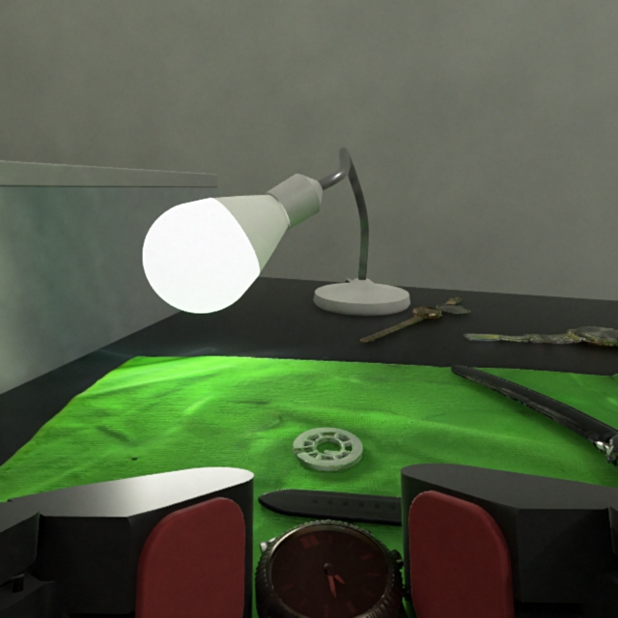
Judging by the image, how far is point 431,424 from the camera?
0.271 m

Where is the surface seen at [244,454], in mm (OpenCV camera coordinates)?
(-34, 78, 240)

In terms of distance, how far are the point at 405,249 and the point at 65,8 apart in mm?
1105

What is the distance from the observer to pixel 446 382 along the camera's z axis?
0.329 meters

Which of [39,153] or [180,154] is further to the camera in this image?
[39,153]

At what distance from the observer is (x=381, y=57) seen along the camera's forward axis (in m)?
1.001

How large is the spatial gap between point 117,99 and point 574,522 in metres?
1.402

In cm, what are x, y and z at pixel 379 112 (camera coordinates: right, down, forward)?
(16.1, -45.3, 103.1)

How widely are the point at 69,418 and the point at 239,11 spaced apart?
1.106 meters

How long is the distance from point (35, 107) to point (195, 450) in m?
1.440

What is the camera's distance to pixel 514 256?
40.29 inches

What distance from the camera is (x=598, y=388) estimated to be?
1.052 ft

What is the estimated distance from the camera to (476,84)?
0.961 meters

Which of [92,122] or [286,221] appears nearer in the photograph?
[286,221]

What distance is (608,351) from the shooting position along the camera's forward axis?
40.0cm

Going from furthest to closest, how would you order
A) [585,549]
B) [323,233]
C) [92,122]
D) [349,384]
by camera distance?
1. [92,122]
2. [323,233]
3. [349,384]
4. [585,549]

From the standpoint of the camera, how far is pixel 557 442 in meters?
0.252
